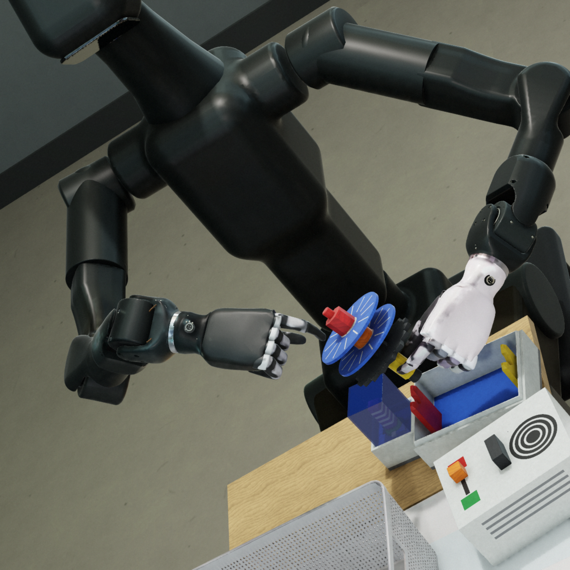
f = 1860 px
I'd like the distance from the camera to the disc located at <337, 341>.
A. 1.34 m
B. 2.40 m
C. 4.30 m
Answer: B
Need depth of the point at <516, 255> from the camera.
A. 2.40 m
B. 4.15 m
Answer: A
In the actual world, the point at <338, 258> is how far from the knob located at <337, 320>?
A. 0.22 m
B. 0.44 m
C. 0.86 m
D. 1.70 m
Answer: B
